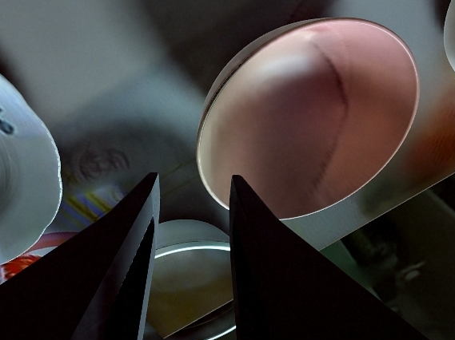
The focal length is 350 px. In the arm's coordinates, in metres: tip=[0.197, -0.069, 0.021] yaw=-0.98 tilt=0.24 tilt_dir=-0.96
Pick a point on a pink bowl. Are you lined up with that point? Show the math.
Pink bowl: pixel (359, 81)
Spot straight below the gripper: (160, 80)
Gap right in the picture ≈ 0.103 m
Gap up in the picture ≈ 0.002 m
Picture right, in the arm's axes = (cos(yaw), sin(yaw)) = (cos(-0.98), sin(-0.98)) = (0.557, -0.830)
Picture up, in the arm's axes = (-sin(yaw), cos(yaw)) = (0.830, 0.557)
Move = gap right · picture right + gap up · picture up = 0.103 · (0.557, -0.830) + 0.002 · (0.830, 0.557) = (0.059, -0.084) m
Goal = tip + move = (0.197, -0.069) + (0.059, -0.084) = (0.256, -0.153) m
Distance to move = √(0.059² + (-0.084)²) = 0.103 m
Lined up (within 0.02 m)? 0.103 ≥ 0.02, so no
